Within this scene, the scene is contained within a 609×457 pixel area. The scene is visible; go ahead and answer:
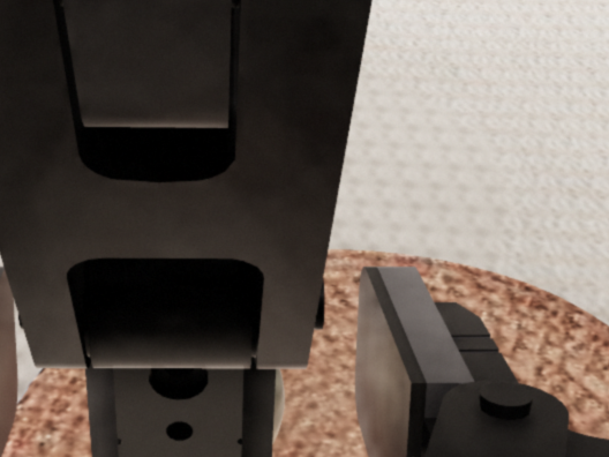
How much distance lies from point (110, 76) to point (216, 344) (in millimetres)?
39

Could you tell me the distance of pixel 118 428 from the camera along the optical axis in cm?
13.2

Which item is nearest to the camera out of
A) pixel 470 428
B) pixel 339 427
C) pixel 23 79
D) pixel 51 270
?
pixel 23 79

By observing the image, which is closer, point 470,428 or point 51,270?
point 51,270

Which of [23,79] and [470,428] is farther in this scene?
[470,428]

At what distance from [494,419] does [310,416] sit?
0.493 ft

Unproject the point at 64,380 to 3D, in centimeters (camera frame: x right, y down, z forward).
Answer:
(-5.4, 3.4, 26.6)

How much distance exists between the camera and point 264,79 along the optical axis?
69mm

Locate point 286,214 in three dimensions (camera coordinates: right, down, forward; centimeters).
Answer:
(-0.1, -0.1, 8.3)

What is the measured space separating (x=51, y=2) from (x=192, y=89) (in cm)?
1.1

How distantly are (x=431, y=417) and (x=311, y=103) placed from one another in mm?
61

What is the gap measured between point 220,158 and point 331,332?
0.210 metres

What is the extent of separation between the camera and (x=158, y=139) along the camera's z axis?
80 millimetres

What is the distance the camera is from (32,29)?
0.065 metres

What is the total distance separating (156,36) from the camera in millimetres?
66

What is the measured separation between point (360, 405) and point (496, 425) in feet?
0.155

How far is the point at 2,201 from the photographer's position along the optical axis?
0.080 m

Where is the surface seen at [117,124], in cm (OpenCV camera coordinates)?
(-1.2, -0.6, 7.3)

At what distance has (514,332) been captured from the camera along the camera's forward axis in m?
0.290

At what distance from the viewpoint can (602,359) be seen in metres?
0.283

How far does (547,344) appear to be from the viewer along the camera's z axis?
0.286 metres

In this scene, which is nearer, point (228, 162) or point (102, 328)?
point (228, 162)

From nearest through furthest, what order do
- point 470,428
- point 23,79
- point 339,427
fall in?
point 23,79 < point 470,428 < point 339,427
